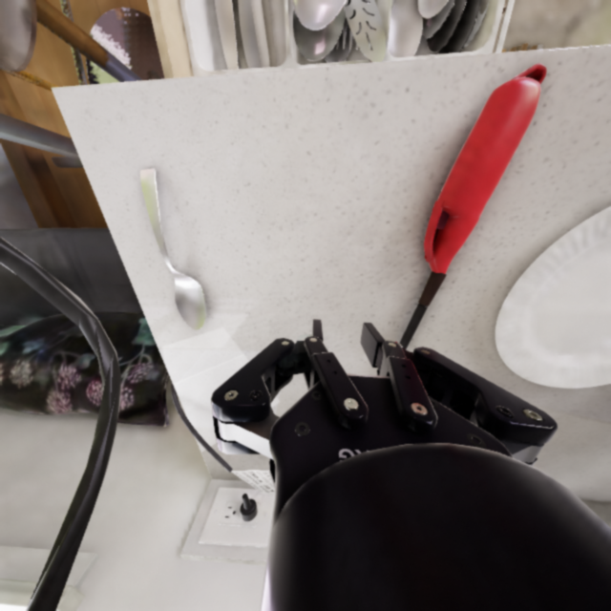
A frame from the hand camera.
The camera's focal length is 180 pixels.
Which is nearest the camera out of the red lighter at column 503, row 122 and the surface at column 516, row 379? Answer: The red lighter at column 503, row 122 is the nearer one.
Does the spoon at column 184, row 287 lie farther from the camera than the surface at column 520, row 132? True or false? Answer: True.
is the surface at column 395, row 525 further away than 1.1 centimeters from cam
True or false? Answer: True.
